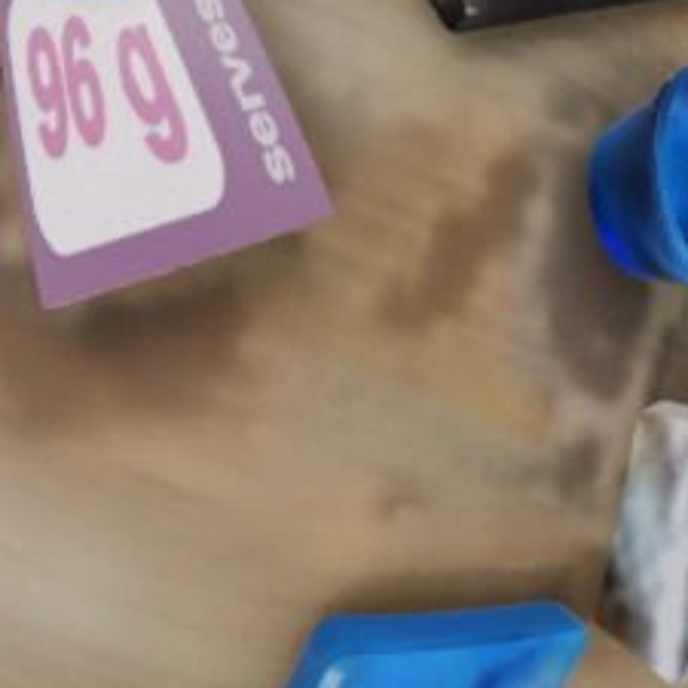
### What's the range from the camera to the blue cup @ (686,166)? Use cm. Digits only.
20.0

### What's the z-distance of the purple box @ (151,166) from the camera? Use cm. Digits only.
12.5

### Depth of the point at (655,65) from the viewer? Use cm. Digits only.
20.2

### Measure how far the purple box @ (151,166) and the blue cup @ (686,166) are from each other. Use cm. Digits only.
19.7

